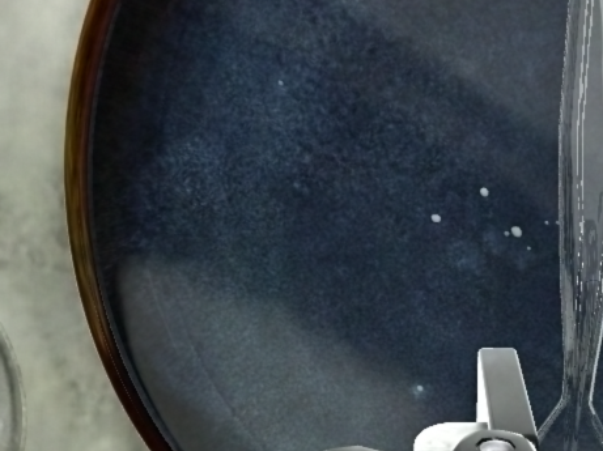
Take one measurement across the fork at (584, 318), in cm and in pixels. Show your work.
True span ≈ 2.1 cm
Edges: (581, 372), (587, 282)
Span in pixels = √((587 − 581)² + (372 − 282)²) = 90 px
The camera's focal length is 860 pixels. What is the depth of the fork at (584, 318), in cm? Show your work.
Depth = focal length × true span ÷ span in pixels = 860 × 2.1 ÷ 90 = 20.1 cm
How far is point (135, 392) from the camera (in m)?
0.197
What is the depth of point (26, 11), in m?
0.198
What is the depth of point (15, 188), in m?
0.214
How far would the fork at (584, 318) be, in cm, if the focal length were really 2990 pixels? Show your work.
Depth = focal length × true span ÷ span in pixels = 2990 × 2.1 ÷ 90 = 69.8 cm
